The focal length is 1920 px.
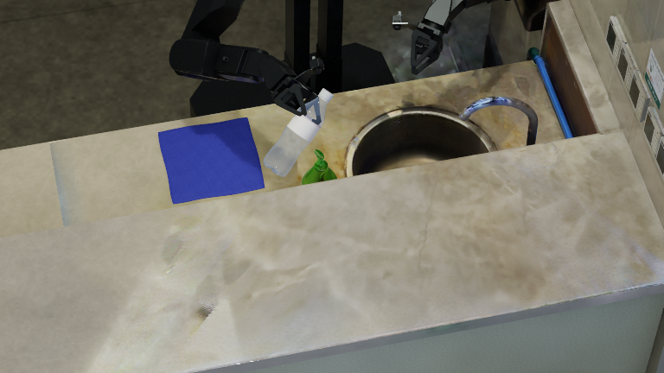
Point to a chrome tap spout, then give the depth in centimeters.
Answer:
[481,102], 453.9 centimeters

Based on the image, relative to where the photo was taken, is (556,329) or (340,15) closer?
(556,329)

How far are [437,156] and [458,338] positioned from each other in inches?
28.31

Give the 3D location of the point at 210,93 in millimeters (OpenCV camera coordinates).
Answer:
(-361, -277, 5714)

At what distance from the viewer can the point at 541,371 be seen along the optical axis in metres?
4.654

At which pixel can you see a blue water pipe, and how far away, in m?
(534, 51), 5.032 m

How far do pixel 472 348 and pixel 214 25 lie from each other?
1045 mm

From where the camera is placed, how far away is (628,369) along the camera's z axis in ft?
15.552

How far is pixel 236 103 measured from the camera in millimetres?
5694

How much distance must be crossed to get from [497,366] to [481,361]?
58 millimetres

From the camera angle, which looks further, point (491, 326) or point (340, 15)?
point (340, 15)

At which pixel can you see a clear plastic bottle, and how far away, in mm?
(290,142), 4479 mm

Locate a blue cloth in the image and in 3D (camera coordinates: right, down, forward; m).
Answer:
[203, 165], at (-0.322, -0.053, 4.811)

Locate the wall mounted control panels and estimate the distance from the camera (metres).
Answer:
[641, 91], 4.395 metres

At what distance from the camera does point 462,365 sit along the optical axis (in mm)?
4549

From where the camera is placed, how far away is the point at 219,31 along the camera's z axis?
15.841 ft

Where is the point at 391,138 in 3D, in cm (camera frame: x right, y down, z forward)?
(15.4, -12.4, 498.3)

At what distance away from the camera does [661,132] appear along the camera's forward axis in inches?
170.05

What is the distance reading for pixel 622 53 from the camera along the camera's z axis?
4483mm

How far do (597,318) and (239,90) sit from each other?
162.3 cm

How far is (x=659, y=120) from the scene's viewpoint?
4.343 m

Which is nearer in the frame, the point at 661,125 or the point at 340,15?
the point at 661,125
